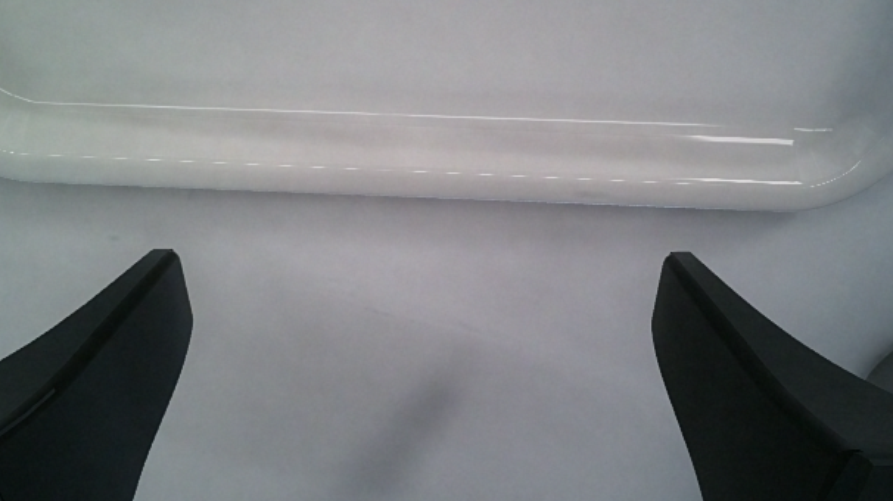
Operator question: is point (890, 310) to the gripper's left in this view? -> No.
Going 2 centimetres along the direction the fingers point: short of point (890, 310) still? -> Yes.
